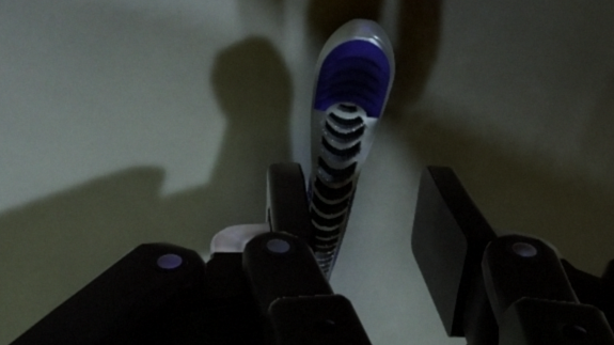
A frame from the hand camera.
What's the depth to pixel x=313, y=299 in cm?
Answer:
10.2 cm
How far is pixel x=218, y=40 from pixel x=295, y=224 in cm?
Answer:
5.3 cm
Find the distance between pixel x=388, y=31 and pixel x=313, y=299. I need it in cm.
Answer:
8.5 cm
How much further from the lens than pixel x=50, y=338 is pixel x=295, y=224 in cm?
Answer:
4.2 cm
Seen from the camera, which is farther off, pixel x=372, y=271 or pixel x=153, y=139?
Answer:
pixel x=372, y=271
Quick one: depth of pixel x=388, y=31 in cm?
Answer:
17.0 cm
